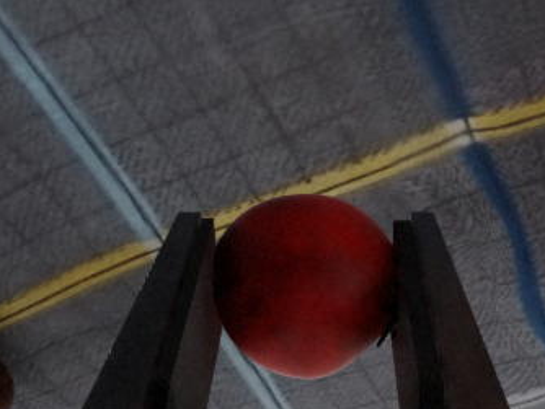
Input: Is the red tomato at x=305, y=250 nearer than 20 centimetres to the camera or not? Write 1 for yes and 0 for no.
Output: 1
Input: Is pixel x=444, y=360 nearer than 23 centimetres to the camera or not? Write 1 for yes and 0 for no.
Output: 1
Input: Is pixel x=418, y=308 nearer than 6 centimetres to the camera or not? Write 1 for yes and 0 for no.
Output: 0
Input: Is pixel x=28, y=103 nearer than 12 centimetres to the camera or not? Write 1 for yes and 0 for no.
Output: 0
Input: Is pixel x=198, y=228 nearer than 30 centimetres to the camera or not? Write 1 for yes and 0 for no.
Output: 1
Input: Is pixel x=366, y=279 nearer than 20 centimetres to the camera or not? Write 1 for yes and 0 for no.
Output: 1
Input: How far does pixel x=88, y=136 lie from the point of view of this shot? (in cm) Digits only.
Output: 21.4
